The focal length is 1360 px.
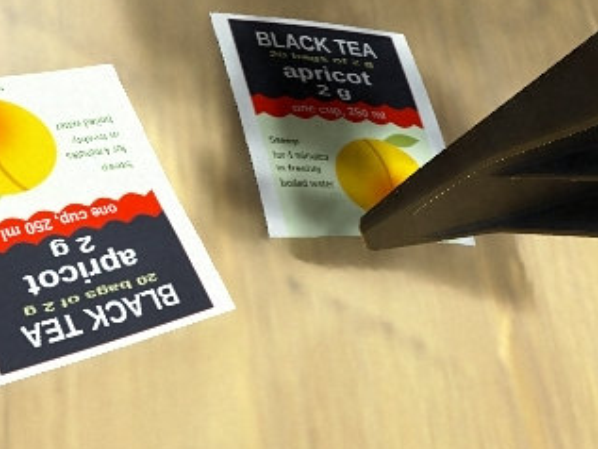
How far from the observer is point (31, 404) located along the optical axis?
25.5 centimetres

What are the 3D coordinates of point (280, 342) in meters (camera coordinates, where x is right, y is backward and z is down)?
(-0.004, -0.287, 0.025)

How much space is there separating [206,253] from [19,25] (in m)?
0.067

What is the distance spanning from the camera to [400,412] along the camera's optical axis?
0.958 ft

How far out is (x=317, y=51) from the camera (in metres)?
0.336

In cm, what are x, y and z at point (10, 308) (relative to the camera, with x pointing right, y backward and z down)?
(-5.5, -26.1, 1.6)

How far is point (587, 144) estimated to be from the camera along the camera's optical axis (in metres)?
0.265

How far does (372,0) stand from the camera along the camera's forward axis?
1.180ft

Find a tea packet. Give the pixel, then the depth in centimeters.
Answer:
[310, 163], 31.4 centimeters

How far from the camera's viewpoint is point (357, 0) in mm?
357

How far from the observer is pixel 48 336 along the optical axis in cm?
26.2

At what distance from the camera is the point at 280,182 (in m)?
0.307

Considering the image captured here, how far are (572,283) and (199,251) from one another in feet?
0.334
